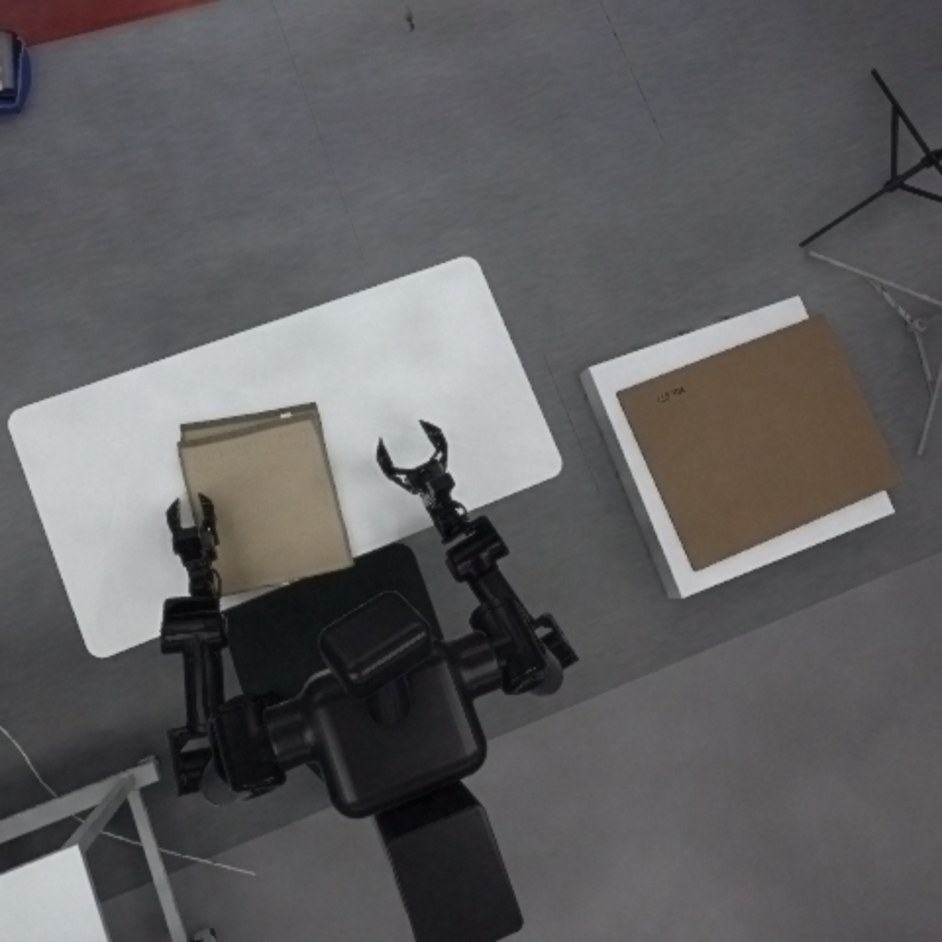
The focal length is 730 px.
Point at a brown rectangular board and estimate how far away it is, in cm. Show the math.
Pixel: (738, 422)
Endpoints: (722, 351), (798, 527)
Apparent size = sqrt((798 - 722)^2 + (527 - 351)^2) = 192 px
Real size ≈ 67.8 cm
Distance = focal length * real size / apparent size = 730 * 67.8 / 192 = 257.8 cm
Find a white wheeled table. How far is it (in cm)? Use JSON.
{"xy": [32, 903], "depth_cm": 157.6}
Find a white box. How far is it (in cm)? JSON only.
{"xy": [672, 554], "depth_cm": 251.5}
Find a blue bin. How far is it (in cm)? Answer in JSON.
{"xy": [6, 108], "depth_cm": 254.8}
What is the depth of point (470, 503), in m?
1.762
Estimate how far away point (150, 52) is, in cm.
268.9
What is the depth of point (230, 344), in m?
1.748
